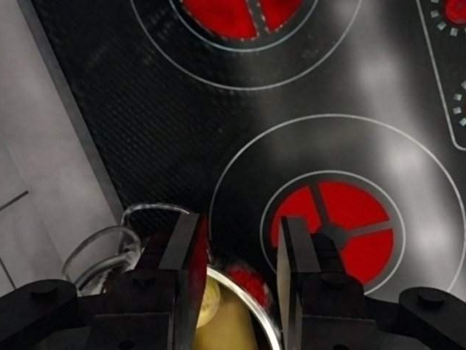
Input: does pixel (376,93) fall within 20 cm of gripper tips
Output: yep
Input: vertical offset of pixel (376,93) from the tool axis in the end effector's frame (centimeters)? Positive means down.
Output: -3.3
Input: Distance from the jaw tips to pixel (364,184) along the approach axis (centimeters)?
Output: 7.7
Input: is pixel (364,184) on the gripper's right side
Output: yep
